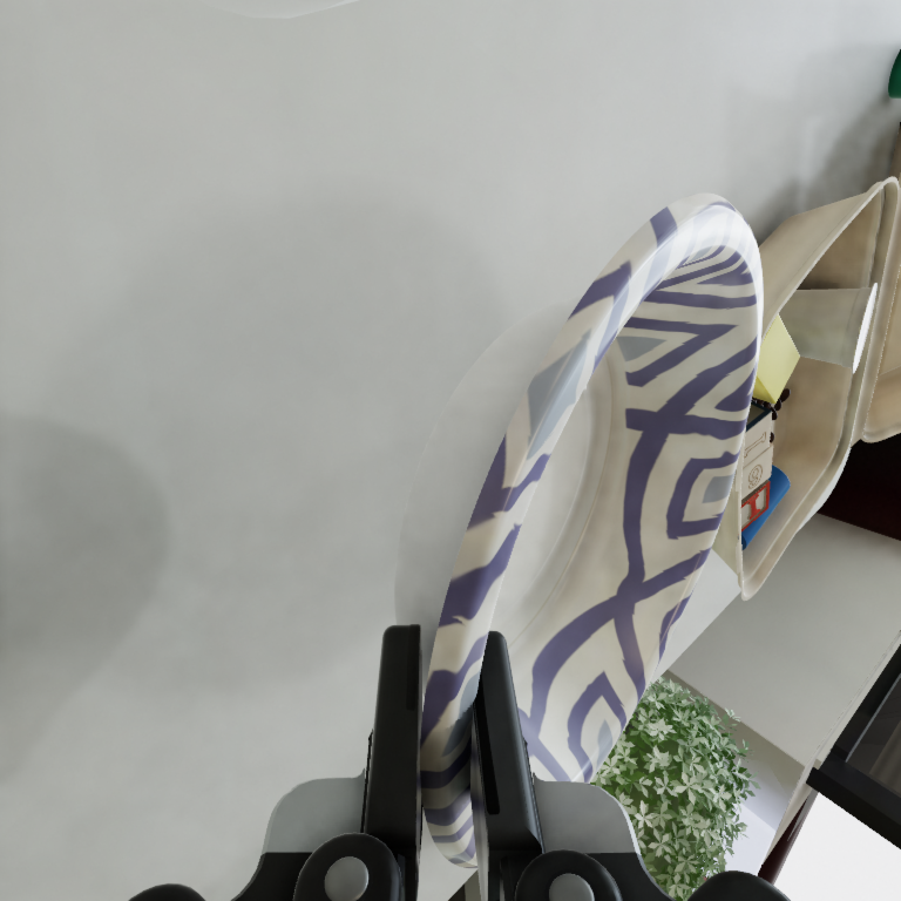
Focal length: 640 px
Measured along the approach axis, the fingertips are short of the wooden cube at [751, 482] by 23.9 cm.
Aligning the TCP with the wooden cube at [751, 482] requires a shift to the right.
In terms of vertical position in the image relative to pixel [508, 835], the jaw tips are further up.
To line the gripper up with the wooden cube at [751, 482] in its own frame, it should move 18.0 cm right and 11.4 cm down.
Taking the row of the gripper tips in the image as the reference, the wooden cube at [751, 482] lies above it.
